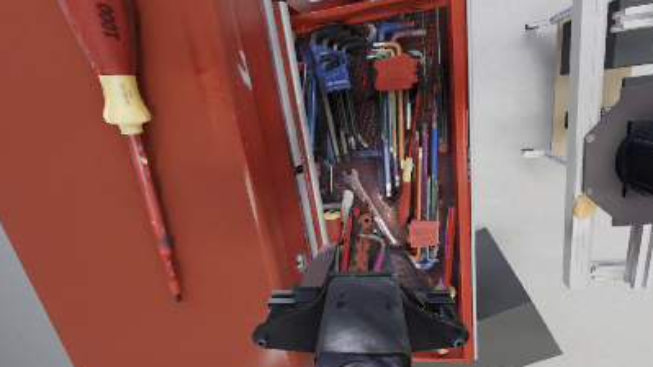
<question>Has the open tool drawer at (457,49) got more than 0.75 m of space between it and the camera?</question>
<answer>No.</answer>
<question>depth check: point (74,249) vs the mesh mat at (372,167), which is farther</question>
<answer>The mesh mat at (372,167) is the farther one.</answer>
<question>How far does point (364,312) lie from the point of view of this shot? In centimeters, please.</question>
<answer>About 9.9 cm.</answer>
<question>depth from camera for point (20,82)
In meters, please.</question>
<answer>Estimated at 0.250 m.</answer>
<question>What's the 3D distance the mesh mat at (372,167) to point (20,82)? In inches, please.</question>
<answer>Estimated: 13.2 in.</answer>
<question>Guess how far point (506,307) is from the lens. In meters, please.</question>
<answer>Around 0.740 m.</answer>
